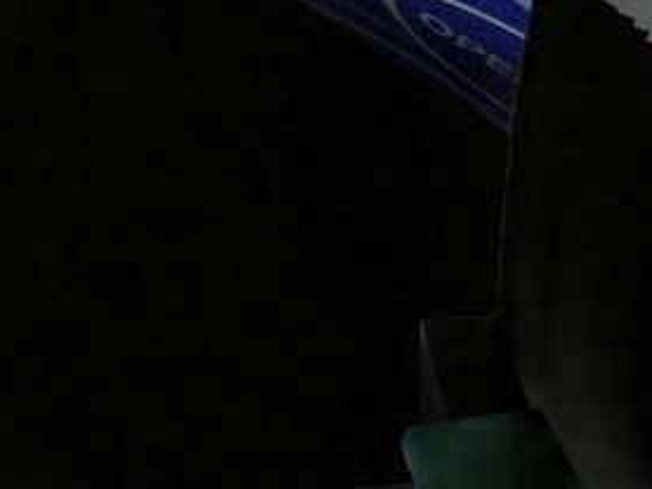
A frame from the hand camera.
### What is the distance between the camera and the black knife located at (598,140)? No need to be exact.
About 14 cm.

### What's the camera depth reading for the surface at (62,116)? No need to be exact.
About 52 cm.

### Looking at this photo, is the surface at (641,409) farther from the camera than the surface at (98,282)? Write 1 for yes and 0 for no.
0

### what's the gap in depth from the surface at (565,60) to the surface at (305,320)
No need to be exact.
About 39 cm.

### I'd like the distance from the camera to the surface at (329,400). No need to be exact.
About 51 cm.

### Along the viewing direction, how far away is the surface at (362,93)? No need to be exact.
About 50 cm.

### If you measured straight from the surface at (565,60) to the black knife located at (598,140) with a ruler, what would you get? No need to be exact.
About 1 cm.

